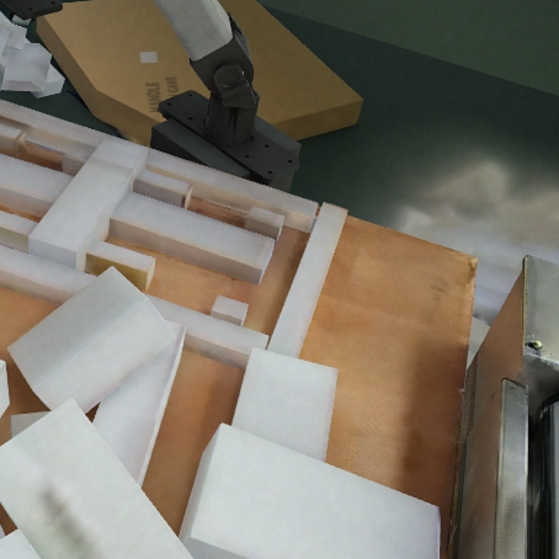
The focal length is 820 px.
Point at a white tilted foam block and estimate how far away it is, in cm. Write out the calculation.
Location: (102, 329)
Opposite edges: (32, 391), (148, 300)
Span in the image = sqrt((148 - 32)**2 + (391 - 300)**2) = 147 px
Actual span ~ 11.4 cm
Depth = focal length * actual span / span in the image = 820 * 11.4 / 147 = 63.6 cm
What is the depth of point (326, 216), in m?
0.949
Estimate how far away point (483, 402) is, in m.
0.789
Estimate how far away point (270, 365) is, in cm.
74.1
